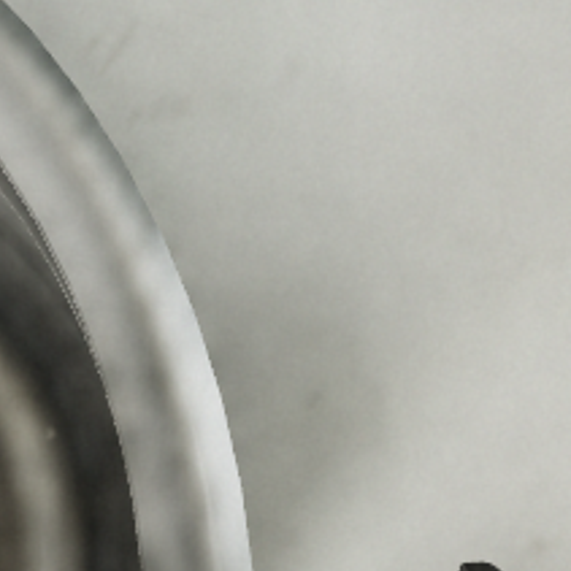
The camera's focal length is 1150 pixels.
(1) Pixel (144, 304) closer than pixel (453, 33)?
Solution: Yes.
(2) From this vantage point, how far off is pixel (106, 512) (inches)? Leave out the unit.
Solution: 6.3
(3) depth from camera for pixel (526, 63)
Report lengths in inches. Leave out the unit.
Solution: 6.1
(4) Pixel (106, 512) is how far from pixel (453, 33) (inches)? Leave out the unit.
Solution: 3.2
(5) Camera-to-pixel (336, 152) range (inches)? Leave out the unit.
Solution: 6.3
